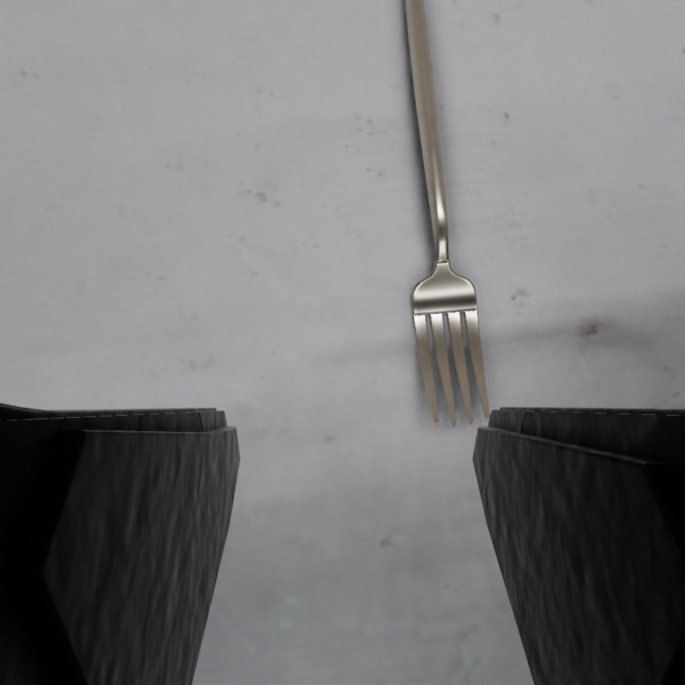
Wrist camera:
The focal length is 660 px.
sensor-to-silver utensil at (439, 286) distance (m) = 0.274
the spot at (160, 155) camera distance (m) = 0.274
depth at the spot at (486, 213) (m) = 0.282
